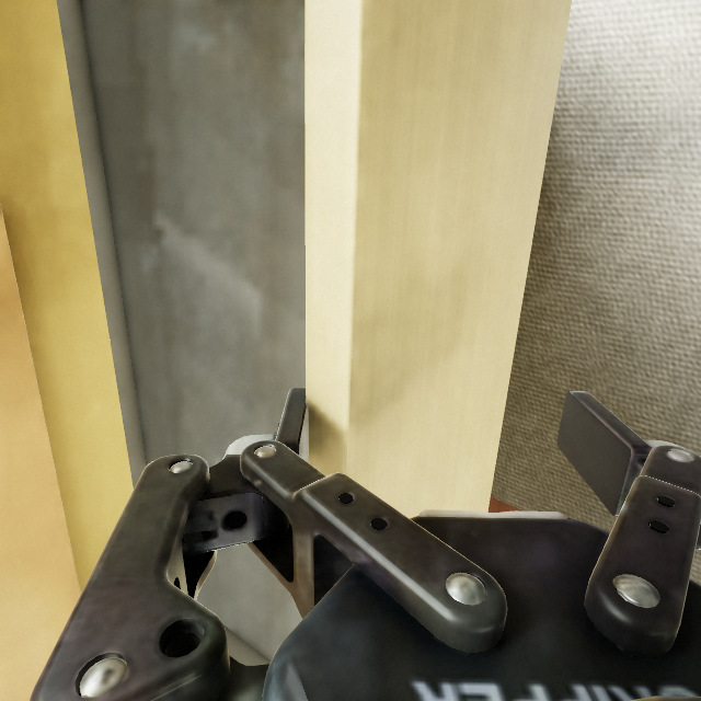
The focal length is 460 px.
Query: is the spot at pixel (480, 622) further away than 10 centimetres from cam
Write 1 for yes and 0 for no.
Result: 0
Query: Length of the straight line joining the spot at pixel (445, 340) and the spot at pixel (0, 638)?
Result: 23.9 centimetres
Query: Can you tell how far the spot at pixel (0, 638) is from the camera?
Result: 20.7 centimetres, roughly.
Query: Estimate the distance between the camera and the spot at pixel (445, 340).
Result: The spot at pixel (445, 340) sits about 19.1 centimetres away.
Query: In this picture, how far from the camera is the spot at pixel (280, 107)?
Result: It's about 31.9 centimetres away.
Query: Find the distance between the spot at pixel (239, 483) and the camera.
Result: Maybe 10.7 centimetres.
